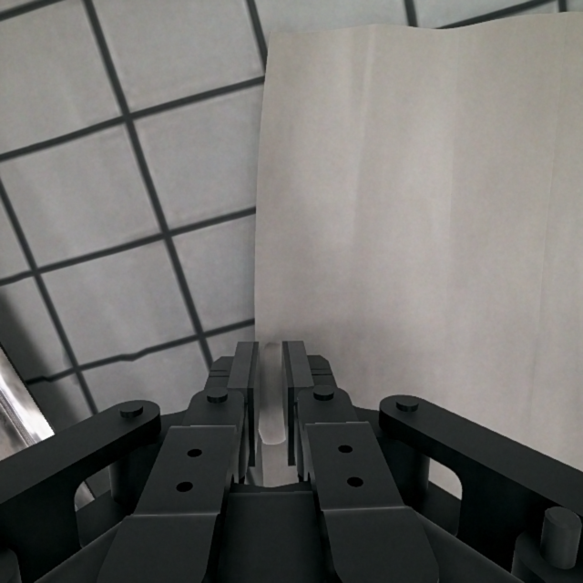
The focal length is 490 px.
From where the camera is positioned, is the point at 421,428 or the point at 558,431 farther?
the point at 558,431

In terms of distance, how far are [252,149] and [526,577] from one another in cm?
13.4

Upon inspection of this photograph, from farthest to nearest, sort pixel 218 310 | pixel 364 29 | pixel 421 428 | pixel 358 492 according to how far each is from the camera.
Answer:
1. pixel 218 310
2. pixel 364 29
3. pixel 421 428
4. pixel 358 492

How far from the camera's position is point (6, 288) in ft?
0.558

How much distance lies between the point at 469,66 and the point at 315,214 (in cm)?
6.7

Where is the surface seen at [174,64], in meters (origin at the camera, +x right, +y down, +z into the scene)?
(-0.037, -0.071, 0.153)

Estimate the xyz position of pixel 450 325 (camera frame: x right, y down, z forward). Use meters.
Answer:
(0.058, 0.012, 0.178)

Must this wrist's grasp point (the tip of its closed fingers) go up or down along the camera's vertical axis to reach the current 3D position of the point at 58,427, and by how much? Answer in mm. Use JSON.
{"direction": "down", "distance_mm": 24}

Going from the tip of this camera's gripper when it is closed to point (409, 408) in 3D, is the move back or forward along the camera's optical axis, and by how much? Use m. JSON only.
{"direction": "back", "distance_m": 0.046}

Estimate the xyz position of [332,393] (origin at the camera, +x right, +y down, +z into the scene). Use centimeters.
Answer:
(0.9, 2.3, 11.2)

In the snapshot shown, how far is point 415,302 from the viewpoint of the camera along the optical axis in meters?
0.176

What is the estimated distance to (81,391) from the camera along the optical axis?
0.181 meters

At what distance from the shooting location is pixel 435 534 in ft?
0.237

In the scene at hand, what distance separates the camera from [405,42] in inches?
6.03

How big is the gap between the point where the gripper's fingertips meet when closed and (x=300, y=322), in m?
0.026

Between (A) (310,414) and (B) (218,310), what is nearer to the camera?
(A) (310,414)

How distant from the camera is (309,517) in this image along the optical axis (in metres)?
0.076

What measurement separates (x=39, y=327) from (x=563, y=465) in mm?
164

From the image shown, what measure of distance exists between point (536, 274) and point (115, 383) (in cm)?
15.8

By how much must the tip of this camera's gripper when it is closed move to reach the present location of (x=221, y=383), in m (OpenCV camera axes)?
(-0.013, -0.002, -0.019)

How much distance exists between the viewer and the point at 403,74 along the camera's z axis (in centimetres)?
15.6

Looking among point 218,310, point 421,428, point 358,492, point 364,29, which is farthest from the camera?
point 218,310

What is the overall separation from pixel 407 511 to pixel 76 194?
0.474ft

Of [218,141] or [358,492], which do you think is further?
[218,141]

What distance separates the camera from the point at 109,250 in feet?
0.549

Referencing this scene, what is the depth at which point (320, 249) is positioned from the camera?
0.551 ft
